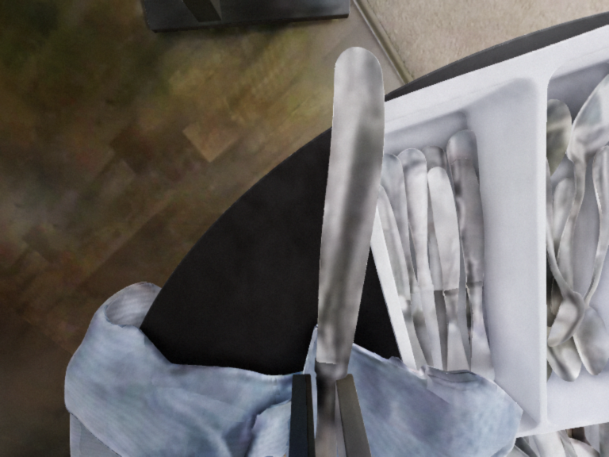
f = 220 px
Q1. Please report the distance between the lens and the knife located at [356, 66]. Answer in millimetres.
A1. 61 mm

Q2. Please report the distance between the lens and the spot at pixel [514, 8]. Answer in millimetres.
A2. 715 mm

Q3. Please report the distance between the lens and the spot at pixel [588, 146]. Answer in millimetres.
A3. 155 mm

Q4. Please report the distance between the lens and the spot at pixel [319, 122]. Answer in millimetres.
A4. 824 mm

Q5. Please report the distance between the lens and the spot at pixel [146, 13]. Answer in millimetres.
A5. 719 mm

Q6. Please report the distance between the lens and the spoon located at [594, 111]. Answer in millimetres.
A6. 146 mm

